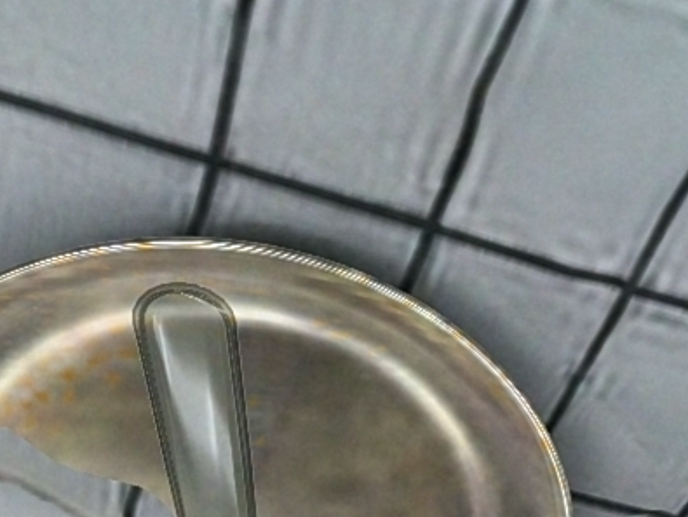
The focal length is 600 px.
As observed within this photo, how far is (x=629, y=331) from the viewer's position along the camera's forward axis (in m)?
0.111

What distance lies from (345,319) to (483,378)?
2.6cm

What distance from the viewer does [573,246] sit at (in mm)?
107

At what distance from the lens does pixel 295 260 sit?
0.297 feet

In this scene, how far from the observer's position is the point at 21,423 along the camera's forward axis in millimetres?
112

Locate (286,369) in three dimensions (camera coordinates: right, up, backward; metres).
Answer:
(-0.011, -0.021, -0.111)

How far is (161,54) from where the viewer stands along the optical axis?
9.4 cm

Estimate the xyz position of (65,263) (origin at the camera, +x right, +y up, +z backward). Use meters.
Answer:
(-0.042, -0.001, -0.090)

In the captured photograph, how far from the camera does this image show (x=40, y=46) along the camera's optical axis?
0.302ft

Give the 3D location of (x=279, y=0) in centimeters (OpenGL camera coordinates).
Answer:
(-0.9, 3.7, -9.2)

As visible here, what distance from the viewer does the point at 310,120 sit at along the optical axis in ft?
0.324

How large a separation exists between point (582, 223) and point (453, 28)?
3.9 centimetres

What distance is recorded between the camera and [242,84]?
9.6cm

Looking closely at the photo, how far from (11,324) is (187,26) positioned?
0.186 feet

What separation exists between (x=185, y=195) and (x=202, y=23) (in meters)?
0.026

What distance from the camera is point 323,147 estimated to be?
3.94 inches
